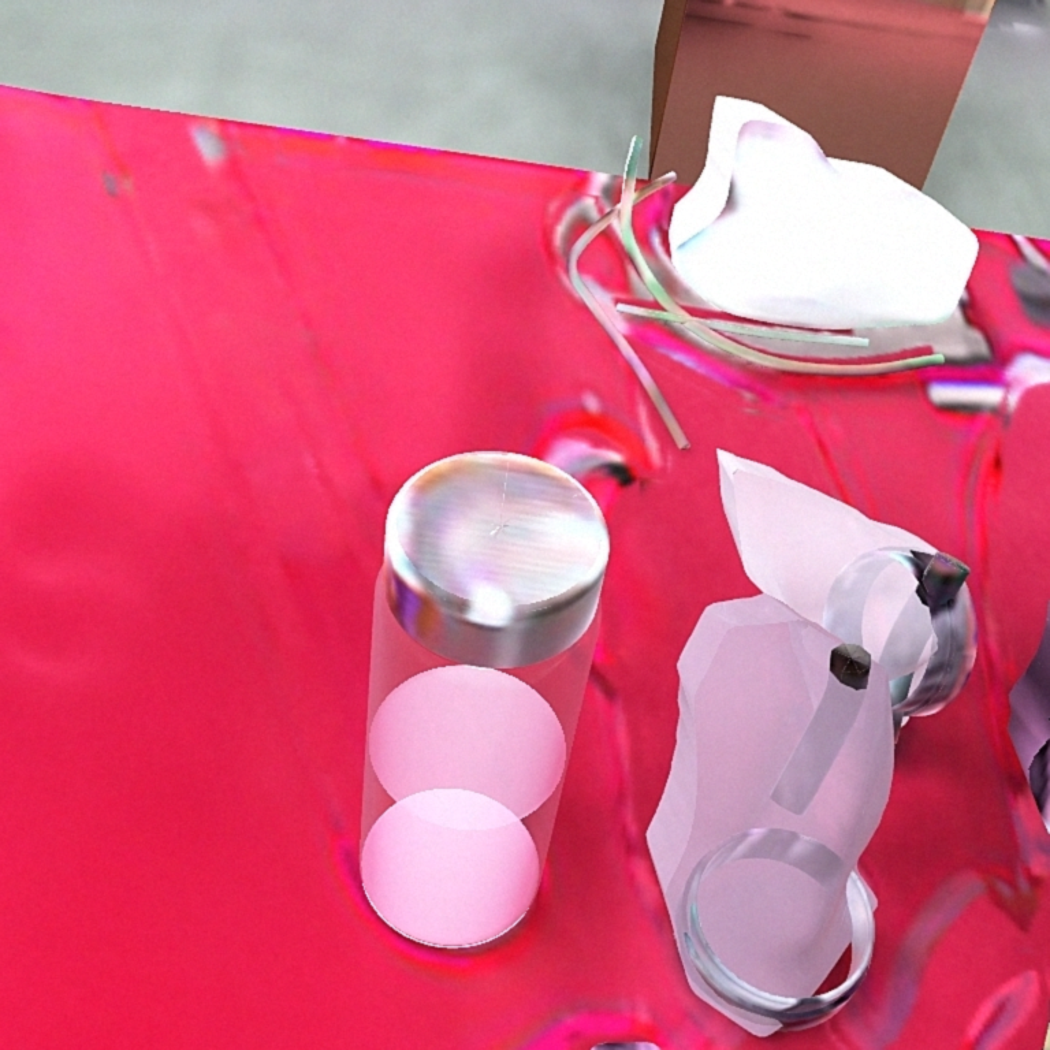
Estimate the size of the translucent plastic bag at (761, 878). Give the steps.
Actual span ≈ 16.0 cm
Opposite edges: (745, 1028), (791, 608)
Span in pixels = √((791 - 745)² + (1028 - 608)²) = 423 px
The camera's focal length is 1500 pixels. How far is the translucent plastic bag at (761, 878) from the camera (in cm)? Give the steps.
Depth = focal length · actual span / span in pixels = 1500 · 16.0 / 423 = 56.7 cm
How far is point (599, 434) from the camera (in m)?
0.773
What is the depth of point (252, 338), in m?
0.791
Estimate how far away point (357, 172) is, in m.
0.913
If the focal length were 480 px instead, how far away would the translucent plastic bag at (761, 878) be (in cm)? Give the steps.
Depth = focal length · actual span / span in pixels = 480 · 16.0 / 423 = 18.2 cm
